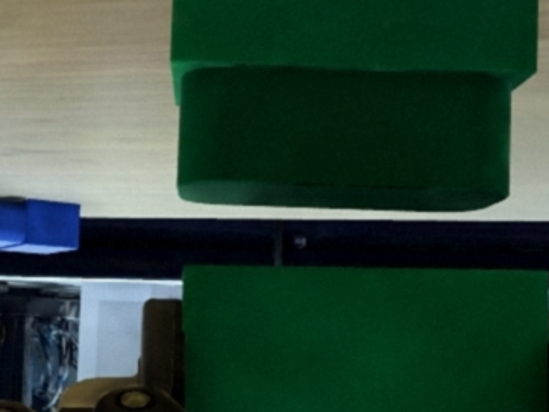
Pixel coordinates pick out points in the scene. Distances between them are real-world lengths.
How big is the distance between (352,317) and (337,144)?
0.030 metres

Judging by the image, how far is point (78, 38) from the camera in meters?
0.258

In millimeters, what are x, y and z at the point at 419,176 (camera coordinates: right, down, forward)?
(25, -5, 155)

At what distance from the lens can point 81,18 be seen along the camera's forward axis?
0.242 m

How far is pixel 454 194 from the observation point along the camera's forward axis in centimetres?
16.0

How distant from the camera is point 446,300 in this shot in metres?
0.153

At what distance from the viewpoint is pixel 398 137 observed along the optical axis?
156 mm

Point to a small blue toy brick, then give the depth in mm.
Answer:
[59,232], 587 mm

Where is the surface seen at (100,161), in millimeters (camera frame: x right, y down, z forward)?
(-89, -23, 446)

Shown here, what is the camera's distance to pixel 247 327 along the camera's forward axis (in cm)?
14.9

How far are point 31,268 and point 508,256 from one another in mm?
420

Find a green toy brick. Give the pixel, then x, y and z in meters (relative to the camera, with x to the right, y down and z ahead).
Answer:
(389,84), at (0.019, -0.021, 0.157)

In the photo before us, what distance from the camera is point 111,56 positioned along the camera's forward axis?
0.903ft

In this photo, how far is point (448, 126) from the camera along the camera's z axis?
15.7cm

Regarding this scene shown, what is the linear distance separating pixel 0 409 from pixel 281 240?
65.7 cm

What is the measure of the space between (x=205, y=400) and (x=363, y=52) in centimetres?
6.5

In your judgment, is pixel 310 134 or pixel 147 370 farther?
pixel 310 134
